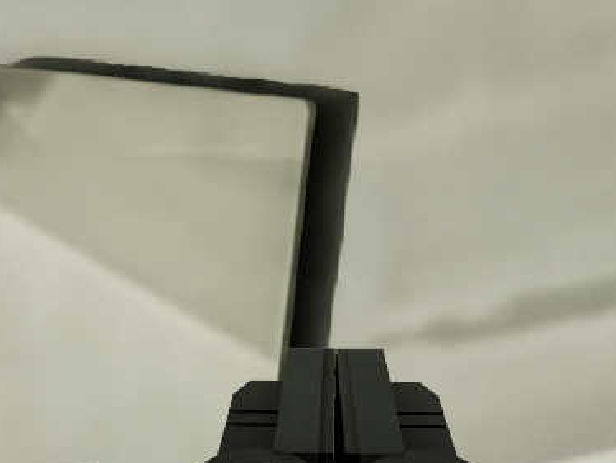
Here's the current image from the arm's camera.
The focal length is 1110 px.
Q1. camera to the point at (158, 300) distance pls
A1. The distance between the lens and the point at (158, 300) is 0.292 m.

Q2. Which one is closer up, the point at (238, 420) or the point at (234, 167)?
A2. Looking at the point at (238, 420) and the point at (234, 167), what sits nearer the lens is the point at (238, 420).

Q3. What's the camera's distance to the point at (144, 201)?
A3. The point at (144, 201) has a depth from the camera of 0.290 m.

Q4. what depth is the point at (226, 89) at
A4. The range from the camera to the point at (226, 89) is 0.286 m.

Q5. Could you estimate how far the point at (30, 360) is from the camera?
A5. The point at (30, 360) lies at roughly 0.298 m from the camera.

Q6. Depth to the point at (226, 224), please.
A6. In this image, the depth of the point at (226, 224) is roughly 0.288 m.

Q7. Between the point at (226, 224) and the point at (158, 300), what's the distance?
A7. The straight-line distance between the point at (226, 224) and the point at (158, 300) is 0.027 m.

